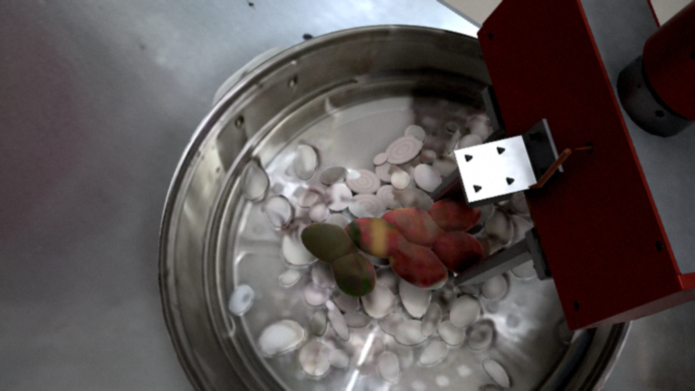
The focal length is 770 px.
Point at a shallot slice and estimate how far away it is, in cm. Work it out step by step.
Position in the image: (279, 343)
Opposite edges: (259, 347), (301, 326)
Span in pixels = √((301 − 259)² + (347 − 326)²) = 47 px
Actual span ≈ 3.0 cm
Distance from the camera = focal length × actual span / span in pixels = 770 × 3.0 / 47 = 49.1 cm
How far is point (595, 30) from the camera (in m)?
0.330
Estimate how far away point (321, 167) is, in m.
0.533
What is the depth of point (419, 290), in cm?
48.7
